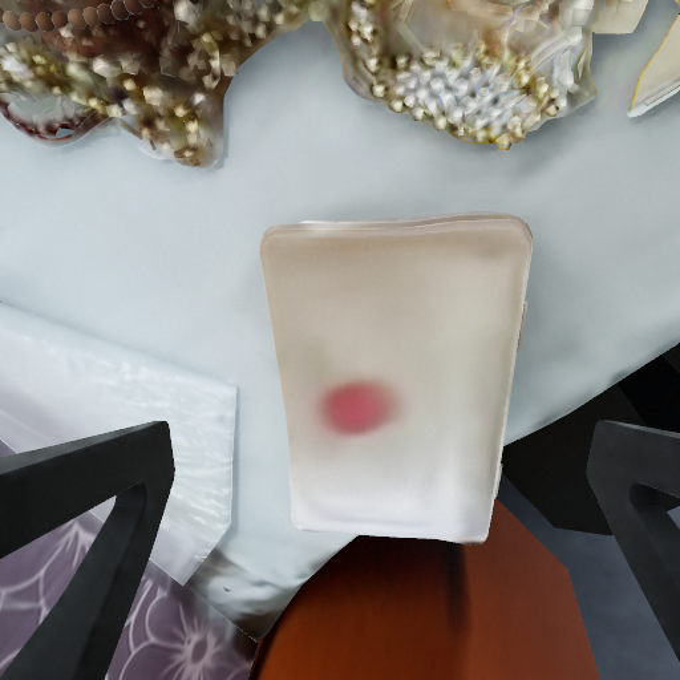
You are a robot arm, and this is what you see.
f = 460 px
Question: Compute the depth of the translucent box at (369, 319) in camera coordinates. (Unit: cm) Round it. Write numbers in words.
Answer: thirteen centimetres

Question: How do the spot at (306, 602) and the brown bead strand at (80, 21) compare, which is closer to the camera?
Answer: the brown bead strand at (80, 21)

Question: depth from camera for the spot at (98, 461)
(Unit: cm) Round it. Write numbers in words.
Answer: seven centimetres

